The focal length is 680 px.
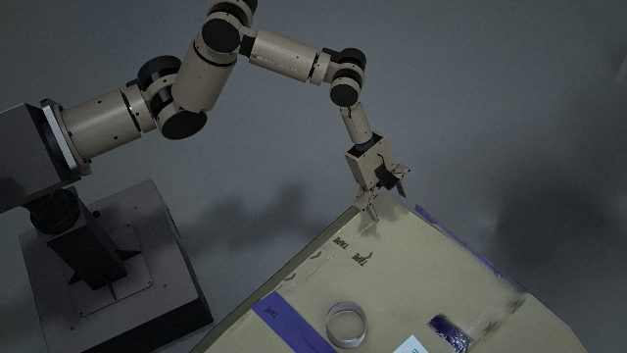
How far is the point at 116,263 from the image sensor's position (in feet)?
7.009

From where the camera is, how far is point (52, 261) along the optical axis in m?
2.287

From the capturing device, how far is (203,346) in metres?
1.535

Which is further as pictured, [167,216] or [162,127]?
[167,216]

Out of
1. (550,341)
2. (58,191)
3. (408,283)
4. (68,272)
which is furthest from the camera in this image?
(68,272)

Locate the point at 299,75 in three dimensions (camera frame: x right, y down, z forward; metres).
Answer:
(-0.026, -0.187, 1.250)

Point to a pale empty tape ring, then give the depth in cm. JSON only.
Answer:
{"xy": [349, 344], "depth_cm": 137.8}

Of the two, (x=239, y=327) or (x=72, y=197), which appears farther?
(x=72, y=197)

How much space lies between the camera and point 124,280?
2218mm

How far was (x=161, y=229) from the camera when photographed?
2.315 meters

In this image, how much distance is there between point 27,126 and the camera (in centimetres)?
137.6

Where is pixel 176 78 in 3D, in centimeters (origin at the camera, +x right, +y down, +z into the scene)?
(-28.2, -20.1, 139.5)

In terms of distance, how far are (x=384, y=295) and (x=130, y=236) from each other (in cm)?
114.3

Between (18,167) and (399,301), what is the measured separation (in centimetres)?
83.9

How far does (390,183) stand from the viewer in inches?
52.70

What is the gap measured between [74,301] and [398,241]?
1206 millimetres

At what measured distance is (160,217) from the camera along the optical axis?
234.1 cm

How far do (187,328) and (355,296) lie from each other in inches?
41.17
